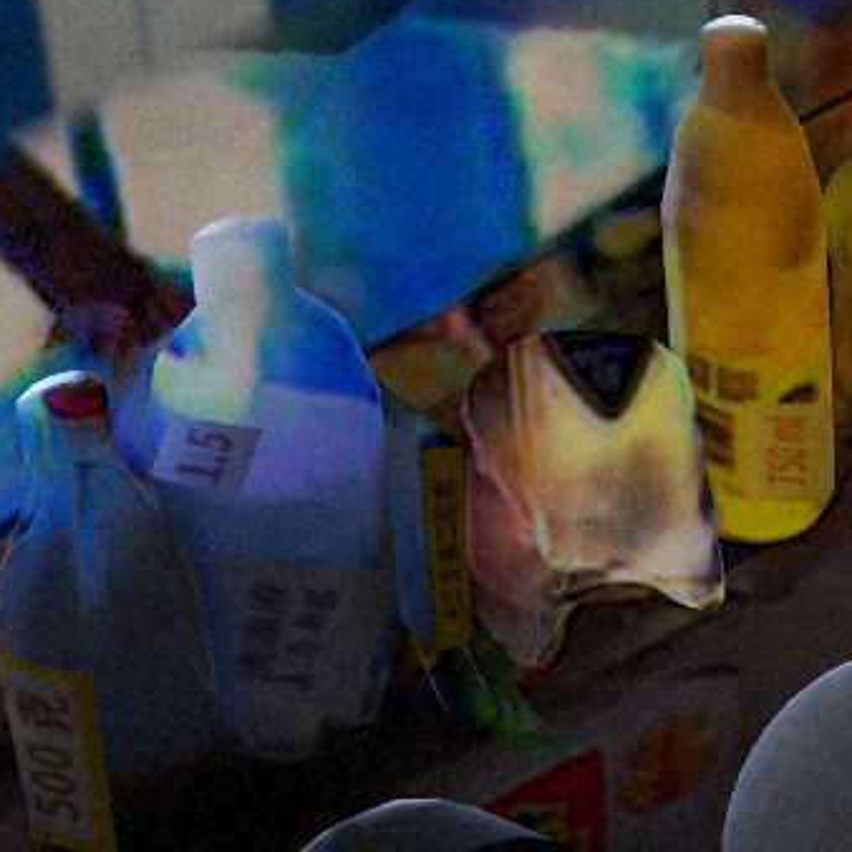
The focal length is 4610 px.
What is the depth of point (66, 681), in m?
1.734
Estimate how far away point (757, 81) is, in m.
1.840
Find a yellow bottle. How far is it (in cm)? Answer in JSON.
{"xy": [782, 409], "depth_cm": 191.1}
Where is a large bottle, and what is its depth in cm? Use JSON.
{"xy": [243, 394], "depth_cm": 174.0}
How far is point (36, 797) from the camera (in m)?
1.779
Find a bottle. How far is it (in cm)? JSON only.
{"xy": [109, 591], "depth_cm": 171.9}
